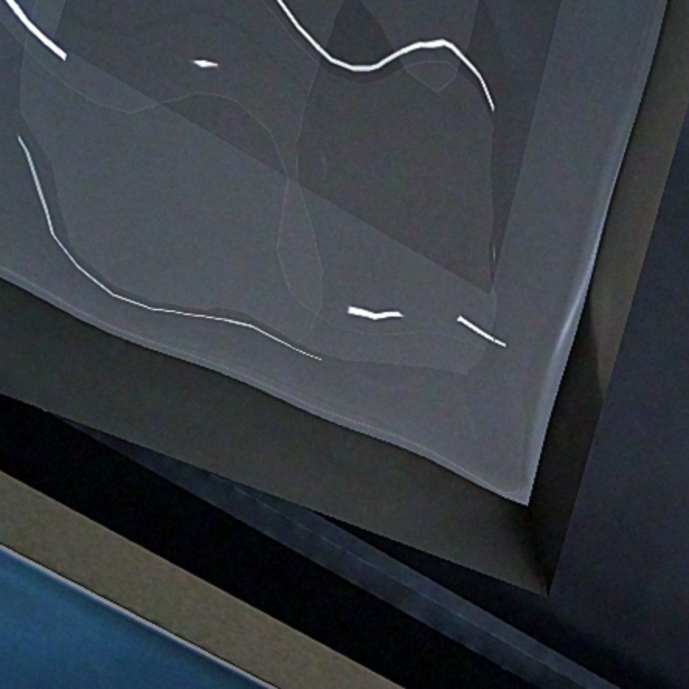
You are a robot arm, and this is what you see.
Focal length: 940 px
Looking at this photo, what's the depth of the spot at pixel column 498, row 683? [cm] Number only. Answer: 120.1
Find the distance between the spot at pixel column 425, row 683 and the camera. [cm] Number only. Answer: 120.9
Is the spot at pixel column 55, row 574 in front of the spot at pixel column 650, row 401, as seen from the camera? Answer: Yes.
What is the distance between the camera and the spot at pixel column 478, row 567? [cm] Number only. Answer: 52.7
Less than 82 centimeters from the camera: is that where the spot at pixel column 650, row 610 is? Answer: No.
